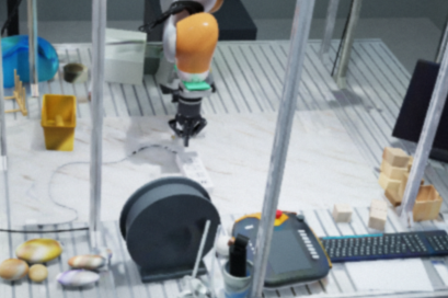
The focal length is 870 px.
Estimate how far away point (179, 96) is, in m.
2.596
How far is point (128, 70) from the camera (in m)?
3.255
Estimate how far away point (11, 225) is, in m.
2.558
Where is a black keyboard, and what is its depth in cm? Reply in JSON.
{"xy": [337, 252], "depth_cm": 253.0}
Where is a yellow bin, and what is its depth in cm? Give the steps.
Location: (58, 110)
Endpoints: (40, 122), (76, 122)
Span in the image = 76 - 40 = 36 px
Physical span ~ 12.1 cm
Distance = focal length * physical span / span in the image = 870 * 12.1 / 36 = 292.4 cm
